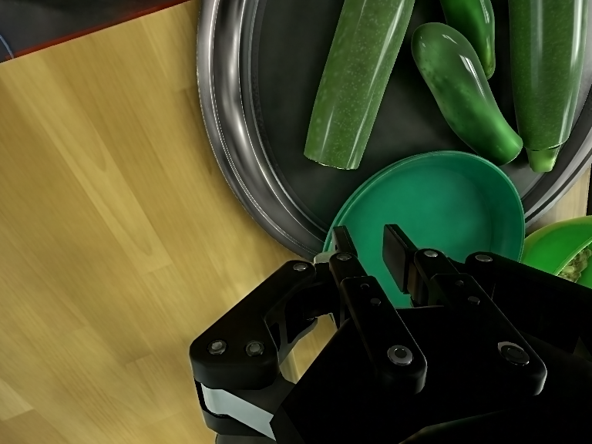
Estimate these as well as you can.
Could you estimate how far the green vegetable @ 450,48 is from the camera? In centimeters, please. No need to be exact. 19 centimeters
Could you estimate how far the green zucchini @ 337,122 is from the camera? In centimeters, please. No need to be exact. 19 centimeters
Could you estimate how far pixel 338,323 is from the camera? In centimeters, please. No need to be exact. 12 centimeters
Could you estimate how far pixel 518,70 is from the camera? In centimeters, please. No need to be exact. 22 centimeters
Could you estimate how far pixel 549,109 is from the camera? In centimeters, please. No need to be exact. 22 centimeters
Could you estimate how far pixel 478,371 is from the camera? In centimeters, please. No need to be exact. 7 centimeters
